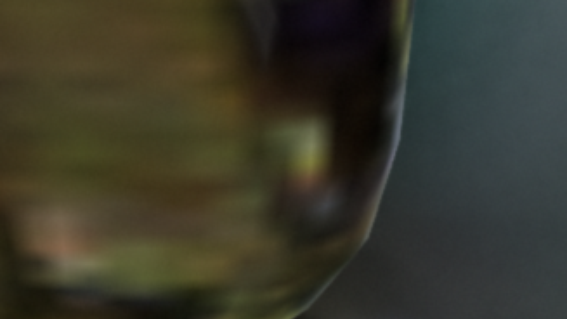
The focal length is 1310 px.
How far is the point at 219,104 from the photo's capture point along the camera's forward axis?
0.092 m

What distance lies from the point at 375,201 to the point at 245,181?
0.042ft

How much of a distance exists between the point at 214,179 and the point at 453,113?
7.2cm

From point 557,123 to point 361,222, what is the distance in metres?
0.068

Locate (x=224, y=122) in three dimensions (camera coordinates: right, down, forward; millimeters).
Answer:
(-4, -3, 93)

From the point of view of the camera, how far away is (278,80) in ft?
0.302

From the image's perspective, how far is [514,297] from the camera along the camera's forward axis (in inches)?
7.06

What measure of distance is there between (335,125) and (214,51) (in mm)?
11

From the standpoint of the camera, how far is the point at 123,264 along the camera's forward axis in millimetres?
99

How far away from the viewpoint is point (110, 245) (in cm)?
9.8

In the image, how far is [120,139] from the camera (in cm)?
9.3

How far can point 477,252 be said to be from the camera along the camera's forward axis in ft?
0.573

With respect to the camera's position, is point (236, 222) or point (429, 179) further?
point (429, 179)

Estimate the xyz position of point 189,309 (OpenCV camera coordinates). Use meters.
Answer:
(-0.007, 0.012, 0.102)

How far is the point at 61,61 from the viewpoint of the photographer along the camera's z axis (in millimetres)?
90

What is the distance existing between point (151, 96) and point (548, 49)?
0.078 metres

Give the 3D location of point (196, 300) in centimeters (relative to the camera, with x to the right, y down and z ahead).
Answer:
(-0.7, 1.1, 10.1)

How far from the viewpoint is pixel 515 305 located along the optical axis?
0.180 metres
